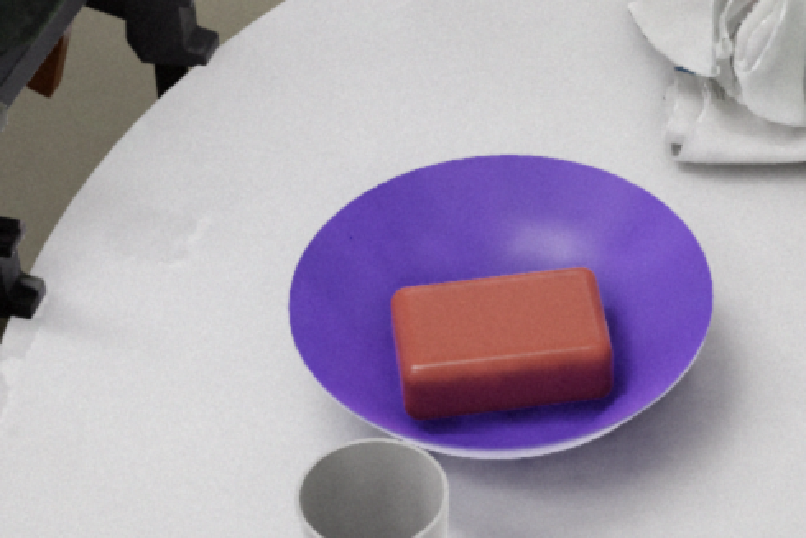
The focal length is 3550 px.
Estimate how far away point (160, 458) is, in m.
1.67
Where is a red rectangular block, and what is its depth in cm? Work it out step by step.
Pixel: (456, 343)
Opposite edges: (396, 355), (608, 330)
Size in the image = sqrt((608 - 396)^2 + (355 - 330)^2) = 213 px
Physical size: about 10.0 cm
Distance = focal length * physical size / size in the image = 3550 * 10.0 / 213 = 166.7 cm
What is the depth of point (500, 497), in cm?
164.5
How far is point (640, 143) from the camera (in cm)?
183.6
